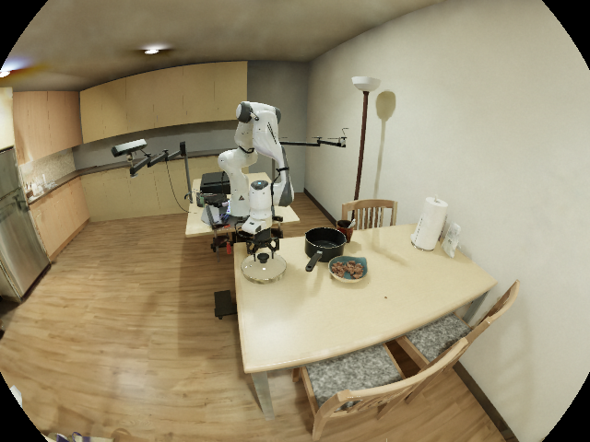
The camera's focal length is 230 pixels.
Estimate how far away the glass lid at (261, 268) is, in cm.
101.4
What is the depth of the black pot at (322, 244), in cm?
114.4
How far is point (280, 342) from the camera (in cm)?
67.7
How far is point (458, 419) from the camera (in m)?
0.768
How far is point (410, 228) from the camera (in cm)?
142.6
